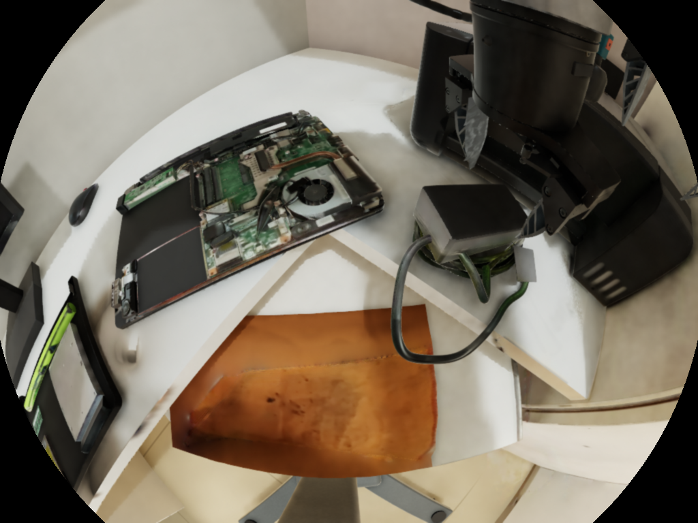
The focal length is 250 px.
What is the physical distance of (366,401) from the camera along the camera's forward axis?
0.25m

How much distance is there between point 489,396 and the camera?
249mm

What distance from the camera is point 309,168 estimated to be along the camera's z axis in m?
0.27

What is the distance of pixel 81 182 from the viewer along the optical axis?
29.2 centimetres

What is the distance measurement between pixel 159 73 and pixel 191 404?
0.65 metres

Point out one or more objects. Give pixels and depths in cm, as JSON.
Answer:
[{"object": "black computer mouse", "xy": [79, 212], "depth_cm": 25.4}, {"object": "green battery pack", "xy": [73, 308], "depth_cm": 18.8}]

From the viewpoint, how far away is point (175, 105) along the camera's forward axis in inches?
16.06

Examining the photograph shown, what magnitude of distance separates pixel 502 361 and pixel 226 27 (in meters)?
0.88

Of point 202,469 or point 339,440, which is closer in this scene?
point 339,440

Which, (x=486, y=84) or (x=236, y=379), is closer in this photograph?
(x=486, y=84)

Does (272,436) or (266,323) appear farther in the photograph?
(266,323)

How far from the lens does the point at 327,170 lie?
9.95 inches

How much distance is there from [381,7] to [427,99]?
47.1 centimetres

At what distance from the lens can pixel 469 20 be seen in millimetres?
89

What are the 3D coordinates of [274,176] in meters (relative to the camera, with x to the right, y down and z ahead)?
(-0.083, -0.095, 0.253)

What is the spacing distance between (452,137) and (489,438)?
0.39 m

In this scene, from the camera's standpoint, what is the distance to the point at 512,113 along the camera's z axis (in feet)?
0.29

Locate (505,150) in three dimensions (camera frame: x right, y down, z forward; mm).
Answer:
(218, -155, 272)
